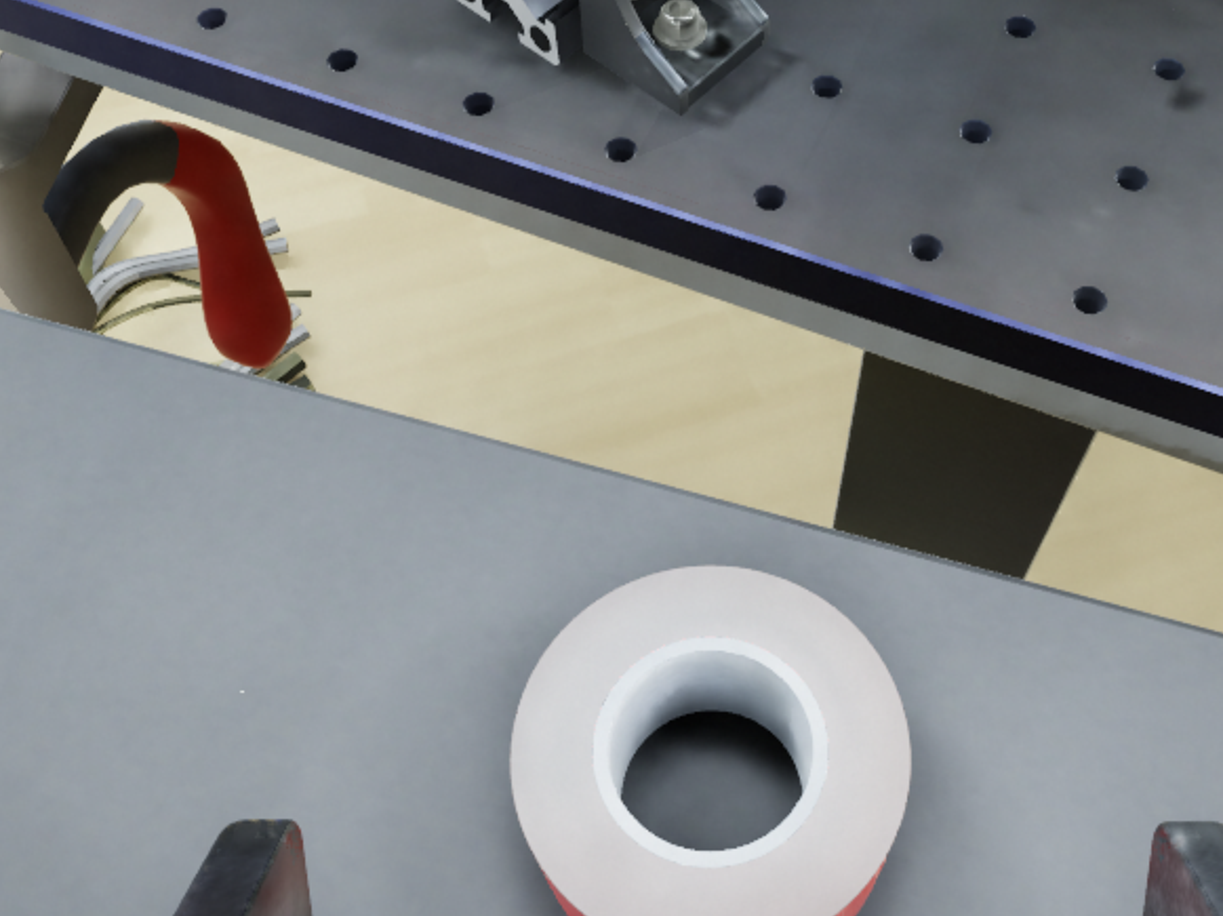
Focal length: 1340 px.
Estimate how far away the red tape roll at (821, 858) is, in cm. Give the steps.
Real span: about 5.1 cm
Edges: (537, 862), (894, 683)
Span in pixels = sqrt((894 - 537)^2 + (862 - 683)^2) = 399 px
Depth = focal length * real span / span in pixels = 1340 * 5.1 / 399 = 17.1 cm
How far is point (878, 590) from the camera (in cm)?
21.0
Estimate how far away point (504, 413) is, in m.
1.083
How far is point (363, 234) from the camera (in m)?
1.175
